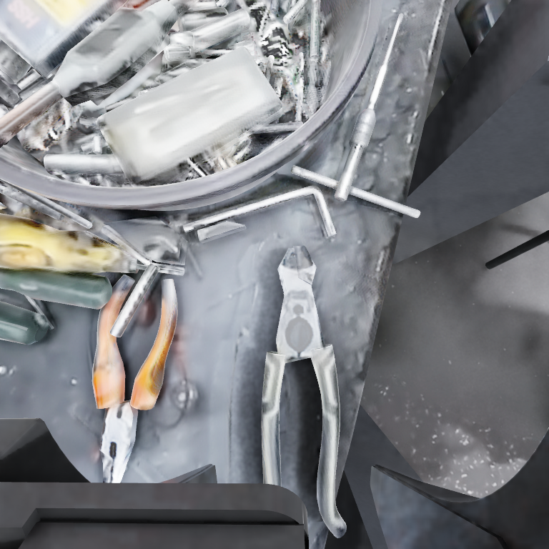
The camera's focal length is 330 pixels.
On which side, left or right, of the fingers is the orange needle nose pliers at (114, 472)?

left

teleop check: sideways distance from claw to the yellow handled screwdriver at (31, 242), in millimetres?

left 158

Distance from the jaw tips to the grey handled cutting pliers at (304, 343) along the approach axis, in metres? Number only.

0.084

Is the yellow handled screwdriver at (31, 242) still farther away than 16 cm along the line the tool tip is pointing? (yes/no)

no

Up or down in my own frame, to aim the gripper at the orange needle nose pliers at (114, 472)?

down

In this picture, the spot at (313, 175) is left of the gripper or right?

right

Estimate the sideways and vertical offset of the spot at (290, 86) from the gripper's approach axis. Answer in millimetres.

left 2, then up 177

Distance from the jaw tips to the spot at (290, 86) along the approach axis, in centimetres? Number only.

15.8

